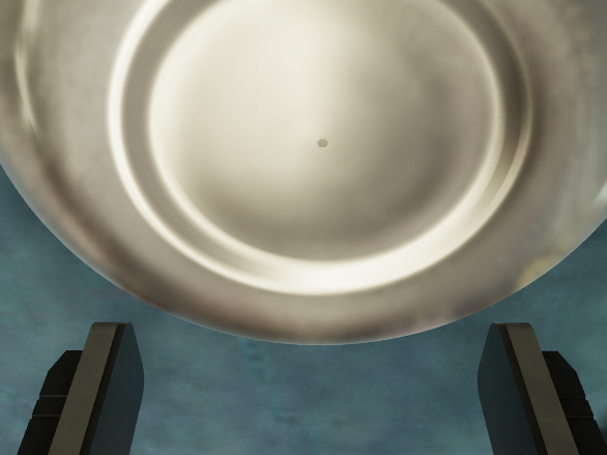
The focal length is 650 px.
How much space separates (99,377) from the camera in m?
0.116

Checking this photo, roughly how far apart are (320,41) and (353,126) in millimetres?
12

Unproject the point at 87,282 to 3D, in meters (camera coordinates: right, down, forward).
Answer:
(-0.053, 0.013, 0.159)

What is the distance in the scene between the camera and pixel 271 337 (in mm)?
108

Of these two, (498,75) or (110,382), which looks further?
(110,382)

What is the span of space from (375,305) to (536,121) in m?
0.037

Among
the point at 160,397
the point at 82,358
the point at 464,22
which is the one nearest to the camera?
the point at 464,22

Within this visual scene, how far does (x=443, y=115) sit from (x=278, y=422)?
0.138 metres

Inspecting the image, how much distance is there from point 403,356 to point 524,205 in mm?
96

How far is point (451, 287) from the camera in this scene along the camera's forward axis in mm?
98

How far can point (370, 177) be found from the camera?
0.086m

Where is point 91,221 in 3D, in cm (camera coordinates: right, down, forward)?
(-2.9, -0.1, 9.0)

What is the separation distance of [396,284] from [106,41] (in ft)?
0.173

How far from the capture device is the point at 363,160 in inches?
3.33

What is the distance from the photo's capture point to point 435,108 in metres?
0.080

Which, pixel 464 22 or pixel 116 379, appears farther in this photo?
pixel 116 379

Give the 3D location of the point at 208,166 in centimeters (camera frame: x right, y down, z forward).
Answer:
(-1.2, -0.8, 8.6)

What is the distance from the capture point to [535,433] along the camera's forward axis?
0.354ft

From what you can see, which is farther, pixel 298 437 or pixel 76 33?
pixel 298 437

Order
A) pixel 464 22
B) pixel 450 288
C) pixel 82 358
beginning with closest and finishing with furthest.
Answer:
pixel 464 22
pixel 450 288
pixel 82 358

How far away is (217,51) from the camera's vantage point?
7.5 cm

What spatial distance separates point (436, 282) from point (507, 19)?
0.133 feet

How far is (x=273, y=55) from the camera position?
2.97 inches
